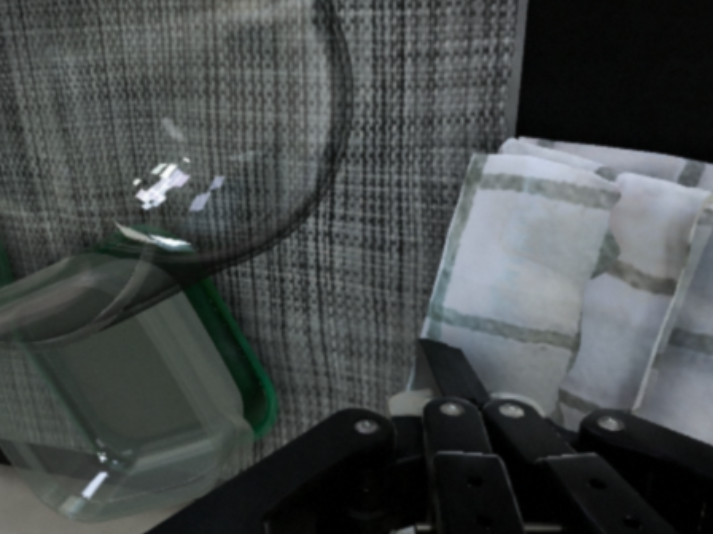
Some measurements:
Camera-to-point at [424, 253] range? 0.196 m
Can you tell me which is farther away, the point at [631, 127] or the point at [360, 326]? the point at [360, 326]
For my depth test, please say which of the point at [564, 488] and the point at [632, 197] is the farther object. the point at [632, 197]
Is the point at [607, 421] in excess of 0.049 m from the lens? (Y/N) Y
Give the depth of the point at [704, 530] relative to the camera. 0.109 m
